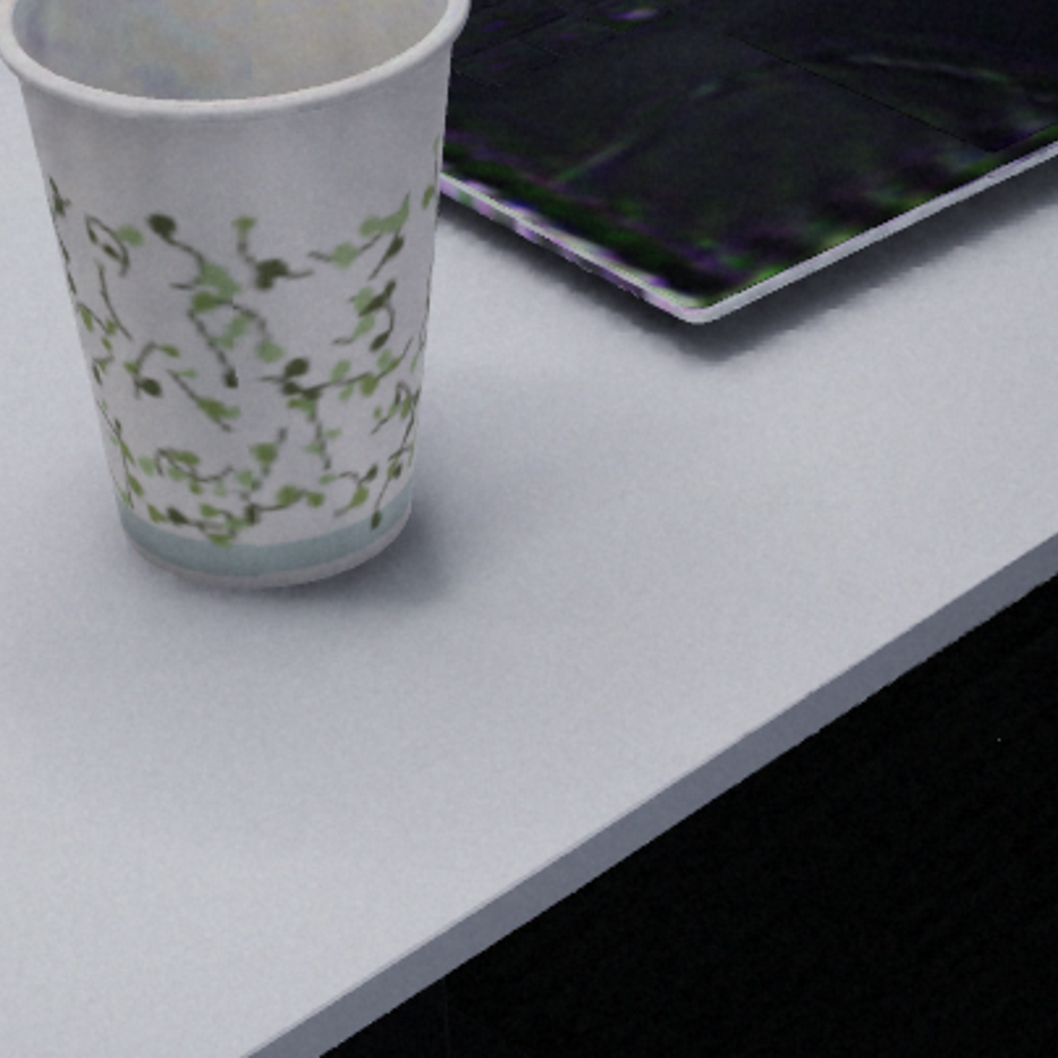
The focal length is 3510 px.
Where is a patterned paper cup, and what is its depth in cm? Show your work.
Position in the image: (231, 43)
Edges: (68, 292), (439, 195)
Span in pixels = √((439 - 68)² + (292 - 195)²) = 383 px
Real span ≈ 7.3 cm
Distance = focal length · real span / span in pixels = 3510 · 7.3 / 383 = 66.9 cm
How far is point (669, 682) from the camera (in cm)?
65.6
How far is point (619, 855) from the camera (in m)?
0.627
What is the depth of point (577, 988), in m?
1.698
